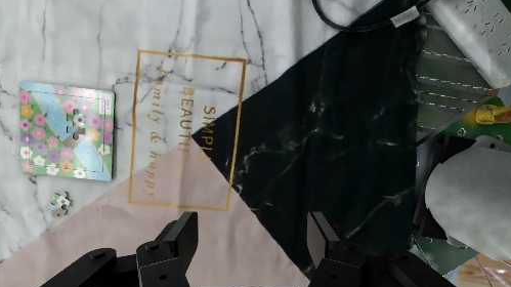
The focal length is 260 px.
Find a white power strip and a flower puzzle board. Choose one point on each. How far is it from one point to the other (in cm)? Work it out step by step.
White power strip: pixel (487, 34), depth: about 39.0 cm
Flower puzzle board: pixel (109, 157), depth: about 43.1 cm
Offset in the image plane: about 62.0 cm
Depth offset = 43.1 - 39.0 = 4.1 cm
Straight-line distance = sqrt(offset in the image plane^2 + depth offset^2) = sqrt(62.0^2 + 4.1^2) = 62.1 cm
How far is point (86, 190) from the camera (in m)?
0.444
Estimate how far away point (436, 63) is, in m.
0.426
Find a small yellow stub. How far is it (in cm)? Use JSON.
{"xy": [491, 113], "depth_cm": 39.8}
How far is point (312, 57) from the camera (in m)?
0.420
